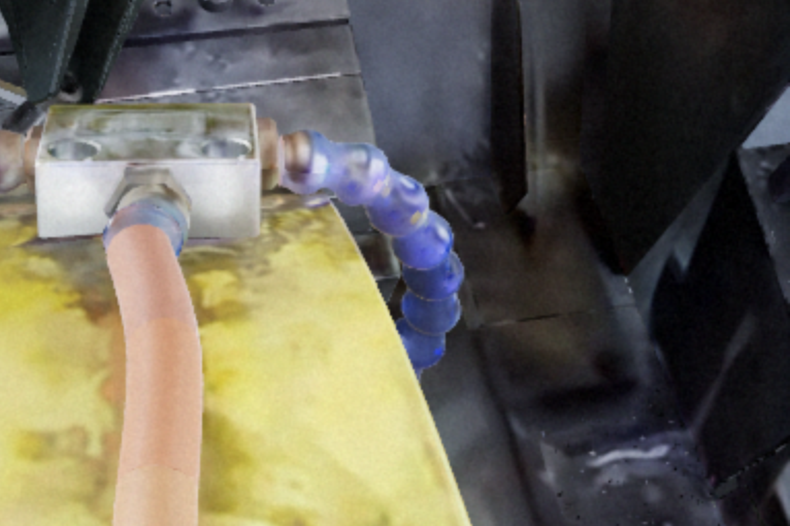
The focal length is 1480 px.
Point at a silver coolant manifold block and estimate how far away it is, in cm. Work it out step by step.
Location: (166, 137)
Edges: (35, 171), (259, 171)
Size in the image = 259 − 35 = 224 px
Physical size ≈ 5.0 cm
Depth = focal length × physical size / size in the image = 1480 × 5.0 / 224 = 33.0 cm
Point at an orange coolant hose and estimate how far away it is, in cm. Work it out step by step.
Location: (168, 397)
Edges: (124, 426), (202, 425)
Size in the image = √((202 − 124)² + (426 − 425)²) = 78 px
Physical size ≈ 1.4 cm
Depth = focal length × physical size / size in the image = 1480 × 1.4 / 78 = 26.6 cm
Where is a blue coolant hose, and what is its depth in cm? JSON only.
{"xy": [359, 170], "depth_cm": 35.6}
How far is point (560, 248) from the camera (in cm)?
106.4
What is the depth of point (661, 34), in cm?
98.4
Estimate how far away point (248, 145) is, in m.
0.340
